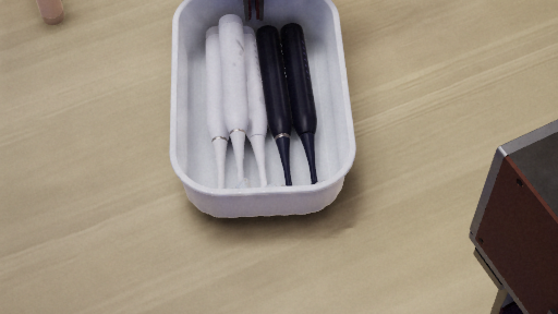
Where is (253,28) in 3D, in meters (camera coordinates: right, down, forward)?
(-0.027, -0.133, 0.896)

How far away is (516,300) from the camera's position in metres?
0.43

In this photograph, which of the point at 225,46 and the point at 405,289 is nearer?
the point at 405,289

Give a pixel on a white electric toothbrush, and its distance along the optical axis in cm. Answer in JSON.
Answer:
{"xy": [227, 44], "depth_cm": 83.7}

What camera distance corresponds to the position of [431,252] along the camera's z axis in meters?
0.77

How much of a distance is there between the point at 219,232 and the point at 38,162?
0.19m

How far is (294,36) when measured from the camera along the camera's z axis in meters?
0.87

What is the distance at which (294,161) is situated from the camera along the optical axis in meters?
0.81

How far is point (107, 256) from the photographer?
2.504 ft

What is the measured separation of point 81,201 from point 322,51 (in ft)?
0.93

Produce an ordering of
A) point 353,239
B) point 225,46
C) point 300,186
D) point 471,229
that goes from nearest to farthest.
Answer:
point 471,229 < point 300,186 < point 353,239 < point 225,46

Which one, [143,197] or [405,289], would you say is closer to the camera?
[405,289]

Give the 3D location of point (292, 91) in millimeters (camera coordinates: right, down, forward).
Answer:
(13, -63, 833)

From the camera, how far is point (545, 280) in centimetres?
39.9

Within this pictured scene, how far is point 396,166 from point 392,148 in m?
0.02

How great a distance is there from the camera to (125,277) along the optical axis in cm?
75.2

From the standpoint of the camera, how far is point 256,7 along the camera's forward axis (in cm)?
84.6

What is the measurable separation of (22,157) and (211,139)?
0.18 m

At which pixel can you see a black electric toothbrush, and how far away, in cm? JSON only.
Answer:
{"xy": [273, 87], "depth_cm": 83.2}
